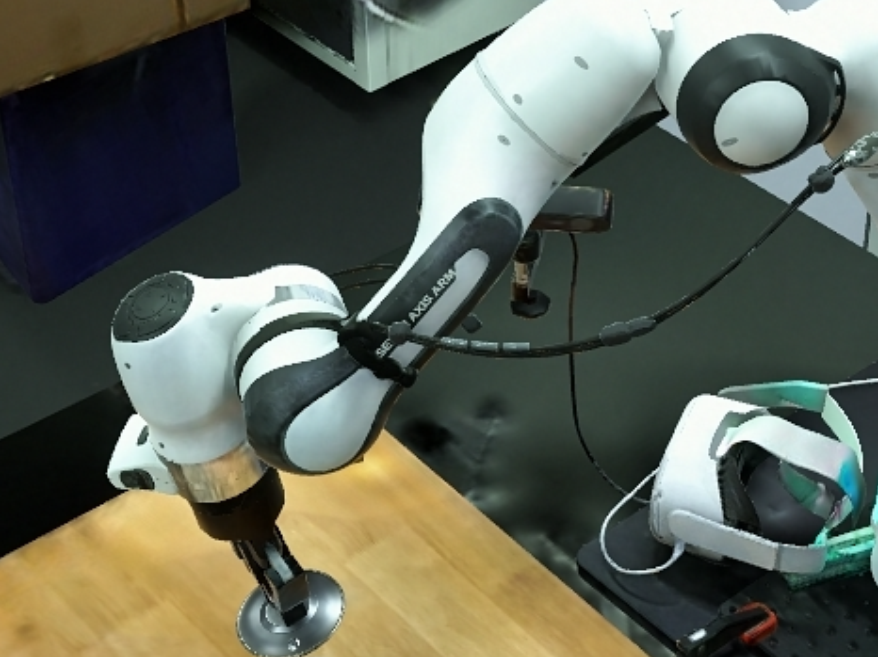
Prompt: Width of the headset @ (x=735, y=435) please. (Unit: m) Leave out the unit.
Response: 0.2

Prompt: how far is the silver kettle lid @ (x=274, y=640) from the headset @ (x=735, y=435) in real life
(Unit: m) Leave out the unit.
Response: 0.5

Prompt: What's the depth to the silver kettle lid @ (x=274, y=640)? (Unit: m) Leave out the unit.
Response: 1.9

